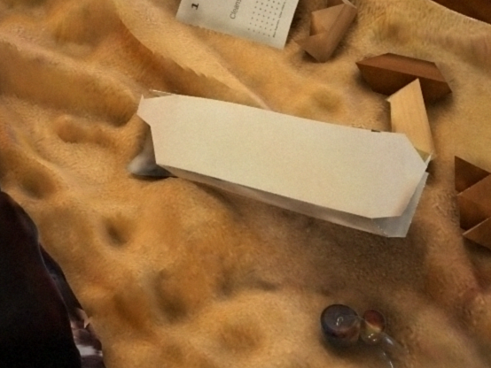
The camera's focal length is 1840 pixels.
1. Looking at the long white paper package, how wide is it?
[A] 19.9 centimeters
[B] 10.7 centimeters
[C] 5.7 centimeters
C
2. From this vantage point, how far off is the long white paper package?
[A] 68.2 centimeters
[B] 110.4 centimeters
B
